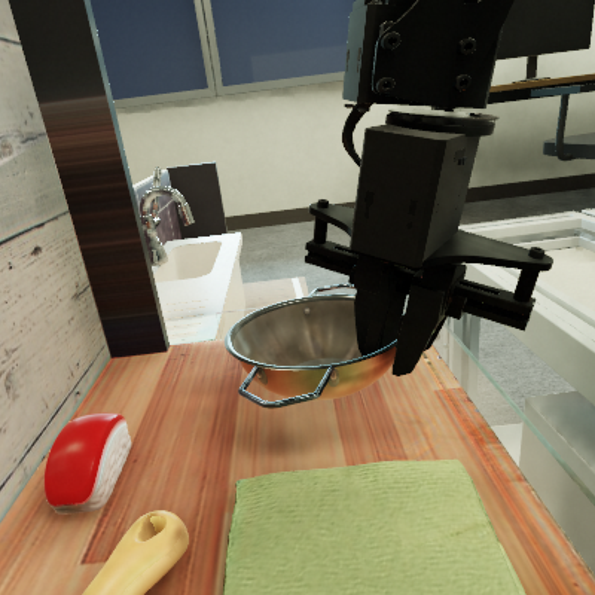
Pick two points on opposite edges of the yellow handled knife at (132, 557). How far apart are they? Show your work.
Real span ≈ 2.2 cm
Edges: (117, 546), (160, 578)
Span in pixels = √((160 - 117)² + (578 - 546)²) = 54 px
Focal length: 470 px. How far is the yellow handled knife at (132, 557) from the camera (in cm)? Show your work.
Distance = focal length · real span / span in pixels = 470 · 2.2 / 54 = 19.1 cm
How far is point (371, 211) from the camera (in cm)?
16.3
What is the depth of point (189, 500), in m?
0.221
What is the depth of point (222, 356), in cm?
35.2
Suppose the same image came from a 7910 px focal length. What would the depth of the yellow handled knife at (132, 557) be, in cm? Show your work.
Distance = focal length · real span / span in pixels = 7910 · 2.2 / 54 = 322.3 cm
